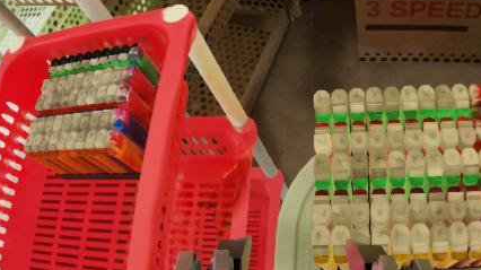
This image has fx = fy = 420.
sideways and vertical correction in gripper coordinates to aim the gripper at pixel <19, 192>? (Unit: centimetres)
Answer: 34.9 to the left, 2.0 down
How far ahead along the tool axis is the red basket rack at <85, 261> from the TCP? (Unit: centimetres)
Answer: 17.6
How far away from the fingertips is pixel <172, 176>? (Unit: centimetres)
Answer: 22.6
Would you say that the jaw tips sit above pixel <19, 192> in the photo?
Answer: no
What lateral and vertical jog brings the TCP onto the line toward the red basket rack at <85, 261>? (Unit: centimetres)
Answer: 22.7 to the left, 8.4 down
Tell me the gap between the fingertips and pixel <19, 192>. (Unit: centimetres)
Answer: 41.9
